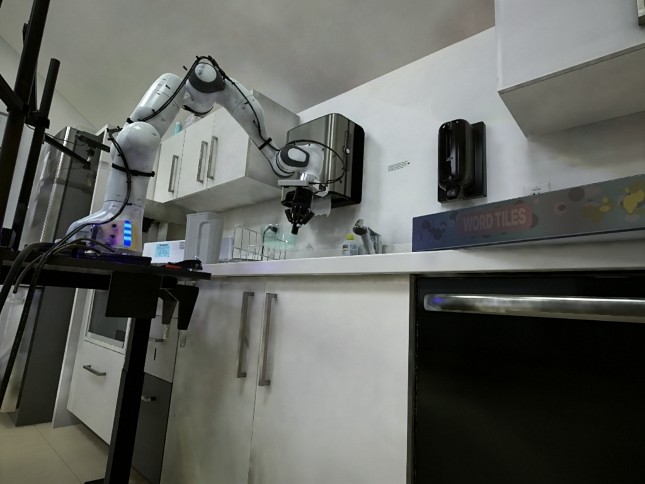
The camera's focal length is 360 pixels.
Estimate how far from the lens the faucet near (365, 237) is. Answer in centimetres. Roughly 125.4 cm.
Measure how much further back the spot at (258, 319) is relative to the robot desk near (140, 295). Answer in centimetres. Roughly 14.1 cm.
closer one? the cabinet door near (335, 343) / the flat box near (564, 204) The flat box.
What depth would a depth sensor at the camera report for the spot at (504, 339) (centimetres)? Roughly 57.5 cm.
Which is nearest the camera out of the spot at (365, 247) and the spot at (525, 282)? The spot at (525, 282).
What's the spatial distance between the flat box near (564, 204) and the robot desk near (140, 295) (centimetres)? Roughly 88.2 cm.
